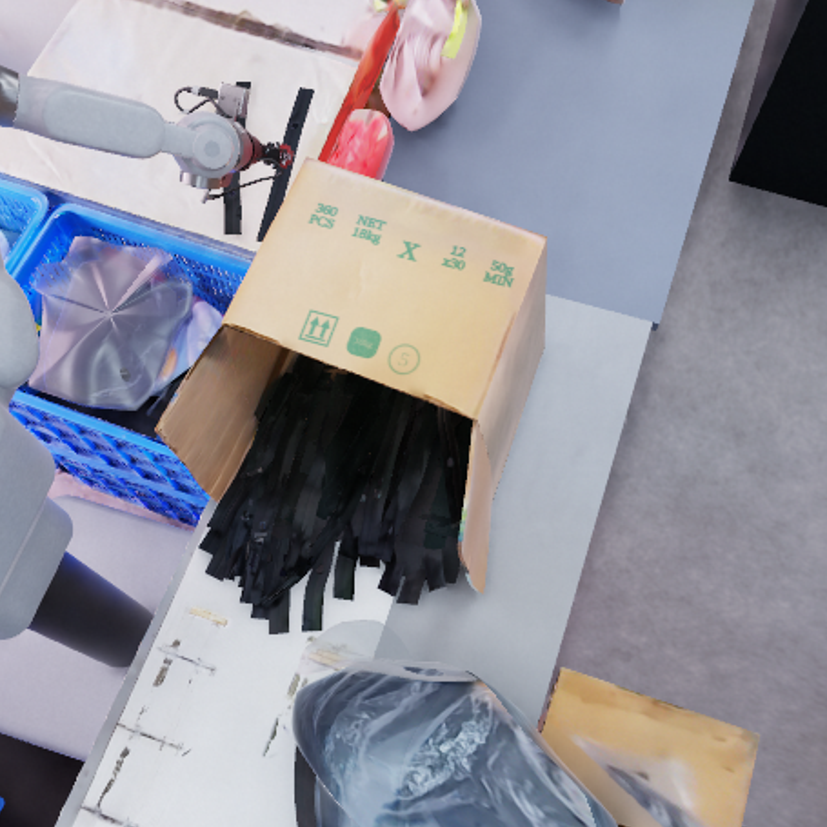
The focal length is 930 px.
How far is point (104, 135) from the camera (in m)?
1.216
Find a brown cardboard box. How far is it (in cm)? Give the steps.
Location: (373, 280)
Edges: (225, 315), (521, 417)
Apparent size = sqrt((521 - 225)**2 + (417 - 315)**2) = 313 px
Real size ~ 45.6 cm
Depth = focal length * real size / apparent size = 930 * 45.6 / 313 = 135.5 cm
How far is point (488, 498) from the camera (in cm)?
135.0
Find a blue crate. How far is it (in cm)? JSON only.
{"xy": [188, 504], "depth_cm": 200.7}
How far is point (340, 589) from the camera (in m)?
1.394
